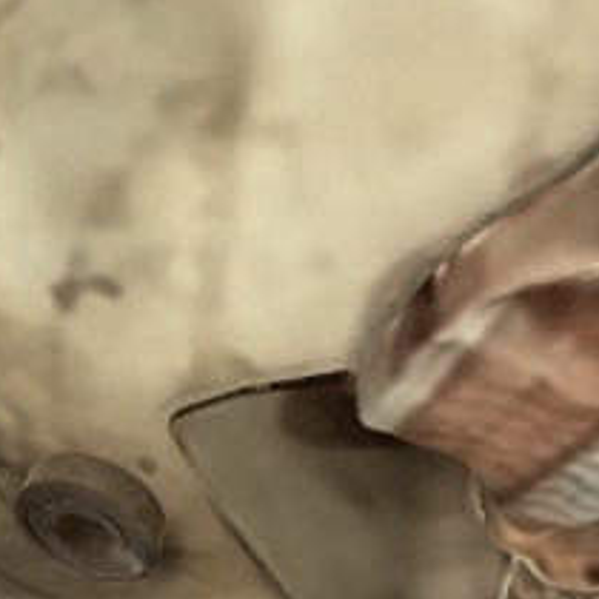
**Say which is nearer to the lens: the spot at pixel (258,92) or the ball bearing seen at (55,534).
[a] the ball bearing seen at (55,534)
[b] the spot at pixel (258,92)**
[b] the spot at pixel (258,92)

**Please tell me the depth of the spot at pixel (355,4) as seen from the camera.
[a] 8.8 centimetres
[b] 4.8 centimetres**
[a] 8.8 centimetres

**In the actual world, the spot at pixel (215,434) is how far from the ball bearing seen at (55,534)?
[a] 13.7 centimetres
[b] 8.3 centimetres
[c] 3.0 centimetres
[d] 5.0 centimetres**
[d] 5.0 centimetres

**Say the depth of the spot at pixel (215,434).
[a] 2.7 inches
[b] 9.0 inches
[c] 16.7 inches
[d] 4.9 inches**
[d] 4.9 inches

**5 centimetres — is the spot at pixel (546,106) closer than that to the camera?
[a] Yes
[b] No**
[b] No

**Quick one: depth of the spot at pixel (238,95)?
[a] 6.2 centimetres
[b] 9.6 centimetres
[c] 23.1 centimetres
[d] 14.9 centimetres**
[b] 9.6 centimetres

